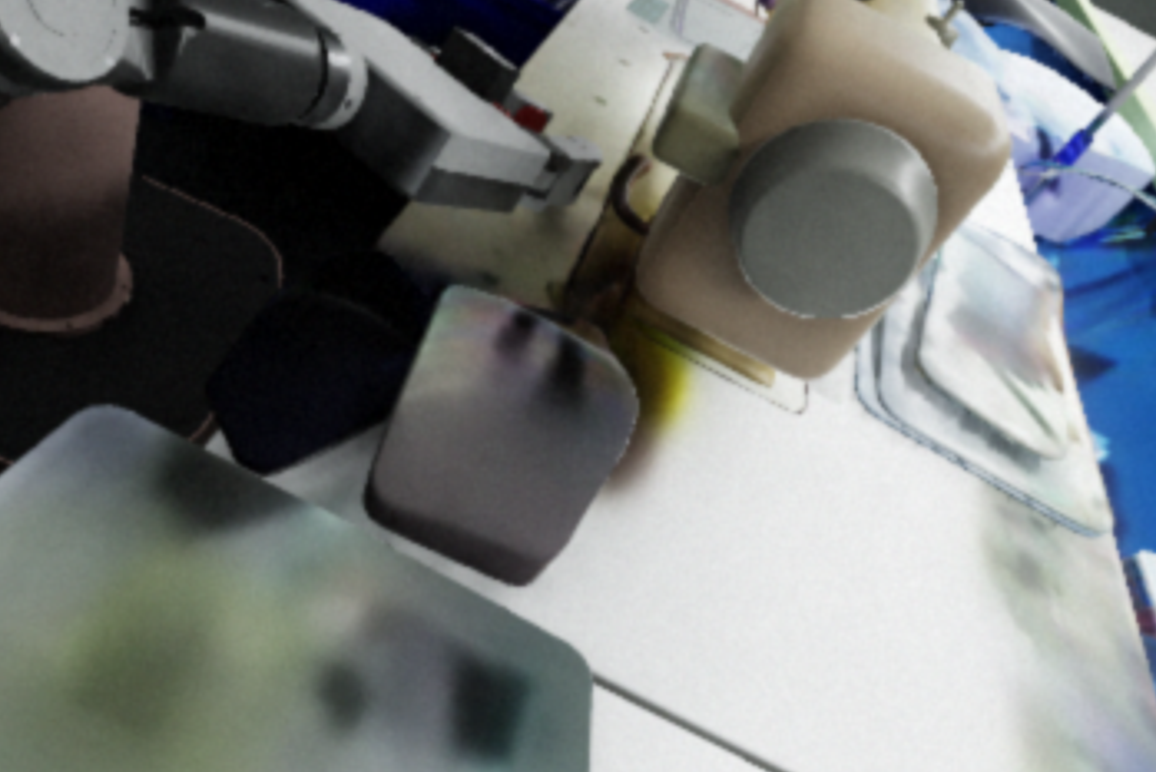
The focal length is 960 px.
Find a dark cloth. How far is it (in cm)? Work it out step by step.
Location: (359, 362)
Edges: (261, 308), (377, 423)
Size in pixels = √((377 - 261)² + (423 - 308)²) = 163 px
Real size ≈ 8.5 cm
Depth = focal length · real size / size in pixels = 960 · 8.5 / 163 = 50.1 cm
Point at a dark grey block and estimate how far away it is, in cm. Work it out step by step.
Location: (475, 495)
Edges: (397, 391), (605, 477)
Size in pixels = √((605 - 397)² + (477 - 391)²) = 225 px
Real size ≈ 10.6 cm
Depth = focal length · real size / size in pixels = 960 · 10.6 / 225 = 45.2 cm
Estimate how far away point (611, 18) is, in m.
0.986
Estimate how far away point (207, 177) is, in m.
1.739
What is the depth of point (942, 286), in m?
0.774
